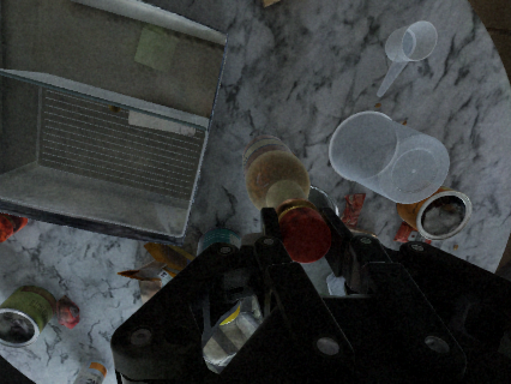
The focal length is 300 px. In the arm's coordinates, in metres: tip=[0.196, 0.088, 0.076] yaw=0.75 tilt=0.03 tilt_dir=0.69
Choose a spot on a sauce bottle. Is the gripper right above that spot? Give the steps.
Sauce bottle: at (289, 177)
Going straight down, the gripper lands at: (276, 185)
Offset right in the picture ≈ 0.002 m
Offset up in the picture ≈ 0.017 m
Picture right, in the arm's axes = (cos(yaw), sin(yaw)) = (cos(0.75), sin(0.75)) = (0.732, 0.682)
Picture up, in the arm's axes = (-sin(yaw), cos(yaw)) = (-0.682, 0.732)
Move = offset right × picture right + offset up × picture up = 0.002 × (0.732, 0.682) + 0.017 × (-0.682, 0.732) = (-0.010, 0.014) m
New position = tip + move = (0.196, 0.088) + (-0.010, 0.014) = (0.186, 0.102) m
Length of the move = √((-0.010)² + 0.014²) = 0.017 m
Lined up (within 0.02 m)? 0.017 < 0.02, so yes
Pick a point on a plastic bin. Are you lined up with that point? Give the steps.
Plastic bin: at (143, 175)
Going straight down, the gripper lands at: (276, 185)
Offset right in the picture ≈ -0.175 m
Offset up in the picture ≈ -0.066 m, after correcting for the viewing angle (in raw pixels, the point is above the landing spot)
Picture right, in the arm's axes = (cos(yaw), sin(yaw)) = (cos(0.75), sin(0.75)) = (0.732, 0.682)
Picture up, in the arm's axes = (-sin(yaw), cos(yaw)) = (-0.682, 0.732)
Move = offset right × picture right + offset up × picture up = -0.175 × (0.732, 0.682) + (-0.066) × (-0.682, 0.732) = (-0.083, -0.168) m
New position = tip + move = (0.196, 0.088) + (-0.083, -0.168) = (0.113, -0.080) m
Length of the move = √((-0.083)² + (-0.168)²) = 0.187 m
Lined up (within 0.02 m)? 0.187 ≥ 0.02, so no
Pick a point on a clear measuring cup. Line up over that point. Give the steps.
Clear measuring cup: at (408, 48)
Going straight down, the gripper lands at: (276, 185)
Offset right in the picture ≈ 0.229 m
Offset up in the picture ≈ 0.123 m
Picture right, in the arm's axes = (cos(yaw), sin(yaw)) = (cos(0.75), sin(0.75)) = (0.732, 0.682)
Picture up, in the arm's axes = (-sin(yaw), cos(yaw)) = (-0.682, 0.732)
Move = offset right × picture right + offset up × picture up = 0.229 × (0.732, 0.682) + 0.123 × (-0.682, 0.732) = (0.084, 0.246) m
New position = tip + move = (0.196, 0.088) + (0.084, 0.246) = (0.280, 0.334) m
Length of the move = √(0.084² + 0.246²) = 0.260 m
Lined up already (within 0.02 m)? 0.260 ≥ 0.02, so no
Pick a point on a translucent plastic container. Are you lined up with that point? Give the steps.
Translucent plastic container: at (403, 159)
Going straight down, the gripper lands at: (276, 185)
Offset right in the picture ≈ 0.169 m
Offset up in the picture ≈ -0.008 m, after correcting for the viewing angle (in raw pixels, the point is above the landing spot)
Picture right, in the arm's axes = (cos(yaw), sin(yaw)) = (cos(0.75), sin(0.75)) = (0.732, 0.682)
Picture up, in the arm's axes = (-sin(yaw), cos(yaw)) = (-0.682, 0.732)
Move = offset right × picture right + offset up × picture up = 0.169 × (0.732, 0.682) + (-0.008) × (-0.682, 0.732) = (0.129, 0.109) m
New position = tip + move = (0.196, 0.088) + (0.129, 0.109) = (0.325, 0.197) m
Length of the move = √(0.129² + 0.109²) = 0.169 m
Lined up (within 0.02 m)? 0.169 ≥ 0.02, so no
